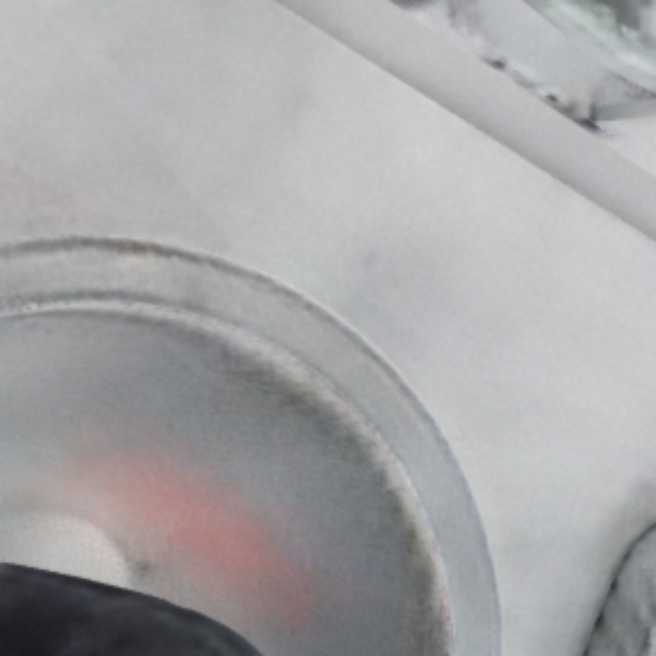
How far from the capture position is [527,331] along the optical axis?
239mm

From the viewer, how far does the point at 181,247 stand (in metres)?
0.203

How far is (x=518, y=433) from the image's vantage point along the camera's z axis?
0.788 feet

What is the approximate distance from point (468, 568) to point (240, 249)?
0.075m

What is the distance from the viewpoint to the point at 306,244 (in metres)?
0.216

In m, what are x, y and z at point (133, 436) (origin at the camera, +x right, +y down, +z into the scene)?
(-0.039, 0.022, 0.246)

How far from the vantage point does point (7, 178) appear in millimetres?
191

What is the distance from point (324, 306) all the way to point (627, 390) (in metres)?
0.070

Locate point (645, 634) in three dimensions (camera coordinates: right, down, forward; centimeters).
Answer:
(5.9, 5.7, 24.1)

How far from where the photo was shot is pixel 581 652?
9.91 inches

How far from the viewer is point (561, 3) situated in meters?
0.119

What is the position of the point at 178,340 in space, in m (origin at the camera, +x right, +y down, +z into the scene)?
(-0.027, 0.002, 0.220)

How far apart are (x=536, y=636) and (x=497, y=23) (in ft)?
0.460

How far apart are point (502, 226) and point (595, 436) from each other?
0.047 m

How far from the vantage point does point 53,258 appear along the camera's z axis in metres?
0.193

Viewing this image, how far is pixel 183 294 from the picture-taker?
204 millimetres
